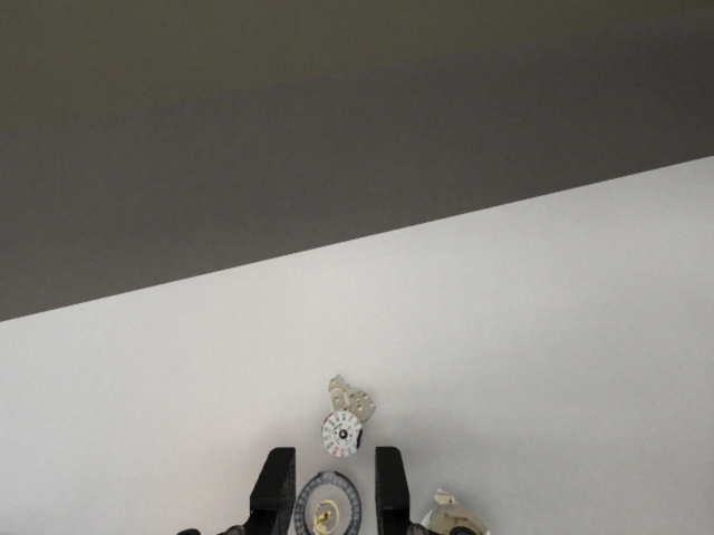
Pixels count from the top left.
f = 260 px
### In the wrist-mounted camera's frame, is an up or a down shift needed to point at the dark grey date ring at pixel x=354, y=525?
Down.

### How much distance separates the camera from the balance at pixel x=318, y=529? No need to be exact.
4 inches.

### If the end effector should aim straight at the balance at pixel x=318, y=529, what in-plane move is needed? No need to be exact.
Left by 0 inches, down by 1 inch.

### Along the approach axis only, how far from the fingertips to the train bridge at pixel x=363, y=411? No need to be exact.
1 inch.

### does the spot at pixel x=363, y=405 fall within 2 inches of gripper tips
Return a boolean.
True

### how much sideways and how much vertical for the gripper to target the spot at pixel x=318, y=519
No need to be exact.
Left by 0 inches, down by 1 inch.

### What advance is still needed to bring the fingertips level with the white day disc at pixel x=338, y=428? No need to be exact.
1 inch.

